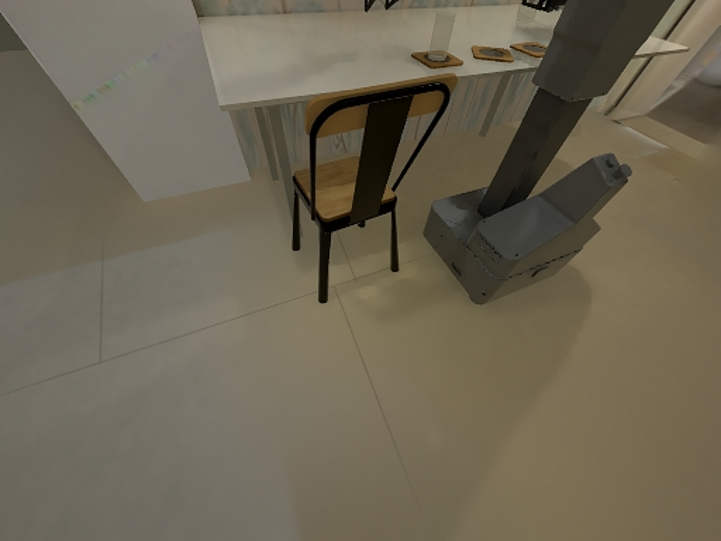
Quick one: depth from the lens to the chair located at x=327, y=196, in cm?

Along the camera's viewing axis, the chair located at x=327, y=196 is 97.0 cm out.

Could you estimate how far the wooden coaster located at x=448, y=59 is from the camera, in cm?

From the lens, the wooden coaster located at x=448, y=59 is about 96.3 cm away.

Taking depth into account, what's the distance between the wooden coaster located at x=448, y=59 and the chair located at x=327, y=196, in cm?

Between the wooden coaster located at x=448, y=59 and the chair located at x=327, y=196, the distance is 65.2 cm.

